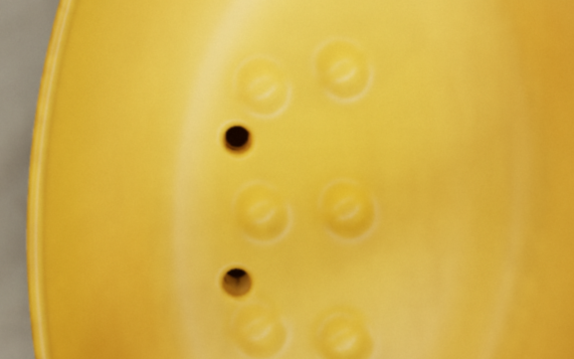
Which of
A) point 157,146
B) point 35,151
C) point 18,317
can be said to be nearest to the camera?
point 35,151

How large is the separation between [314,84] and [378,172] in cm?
1.5

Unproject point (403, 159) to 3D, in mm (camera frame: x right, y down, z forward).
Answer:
(16, -3, 147)

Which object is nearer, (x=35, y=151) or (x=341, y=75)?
(x=35, y=151)

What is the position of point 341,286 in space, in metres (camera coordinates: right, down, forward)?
(0.008, 0.015, 0.148)

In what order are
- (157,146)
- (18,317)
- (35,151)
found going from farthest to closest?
(18,317) → (157,146) → (35,151)

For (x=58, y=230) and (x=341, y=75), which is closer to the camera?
(x=58, y=230)

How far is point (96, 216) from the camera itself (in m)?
0.132

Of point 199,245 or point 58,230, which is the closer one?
point 58,230

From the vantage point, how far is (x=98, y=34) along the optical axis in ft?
0.406

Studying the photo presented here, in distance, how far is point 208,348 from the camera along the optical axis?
148mm

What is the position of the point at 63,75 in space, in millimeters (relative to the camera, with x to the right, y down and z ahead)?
(-25, -12, 114)

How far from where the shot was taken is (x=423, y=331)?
0.491 feet

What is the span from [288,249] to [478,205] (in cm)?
2.8

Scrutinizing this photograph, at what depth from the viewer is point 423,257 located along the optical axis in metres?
0.149

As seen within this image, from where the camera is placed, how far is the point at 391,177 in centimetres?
14.7

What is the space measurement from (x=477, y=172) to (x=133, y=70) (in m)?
0.050

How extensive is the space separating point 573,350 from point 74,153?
2.76 inches

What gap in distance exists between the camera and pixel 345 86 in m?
0.145

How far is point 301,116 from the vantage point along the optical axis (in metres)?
0.146

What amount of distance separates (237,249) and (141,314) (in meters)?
0.016

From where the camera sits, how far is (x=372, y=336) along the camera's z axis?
149mm

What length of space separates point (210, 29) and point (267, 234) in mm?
30
